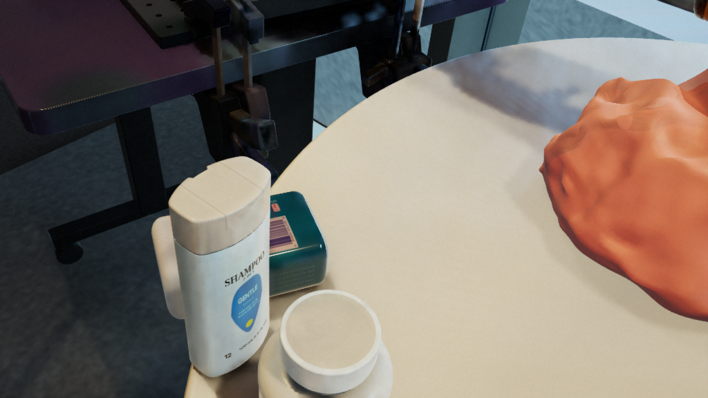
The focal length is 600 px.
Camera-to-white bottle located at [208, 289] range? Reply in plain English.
Roughly 0.264 m.
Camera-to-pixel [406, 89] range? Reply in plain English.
Roughly 0.543 m.
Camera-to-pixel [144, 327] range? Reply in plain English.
Roughly 1.561 m.
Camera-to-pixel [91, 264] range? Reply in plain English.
Roughly 1.699 m.
